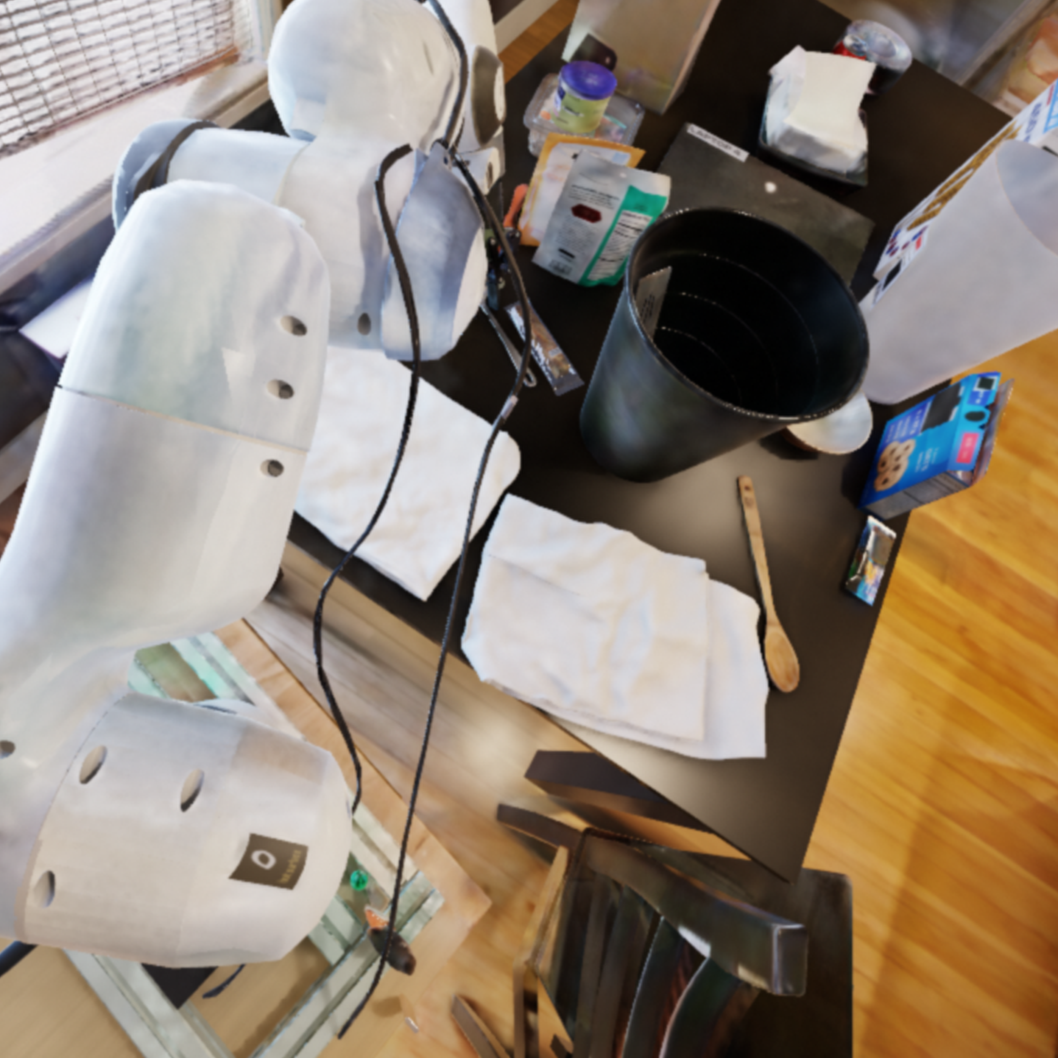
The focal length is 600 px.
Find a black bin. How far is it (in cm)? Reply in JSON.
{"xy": [736, 352], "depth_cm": 78.6}
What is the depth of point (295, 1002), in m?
0.58
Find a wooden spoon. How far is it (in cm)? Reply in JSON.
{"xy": [779, 664], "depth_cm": 78.1}
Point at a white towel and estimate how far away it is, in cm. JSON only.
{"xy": [596, 633], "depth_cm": 73.4}
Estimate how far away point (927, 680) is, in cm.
168.4
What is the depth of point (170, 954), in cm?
25.1
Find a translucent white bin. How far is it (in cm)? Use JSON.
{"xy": [960, 279], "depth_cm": 76.6}
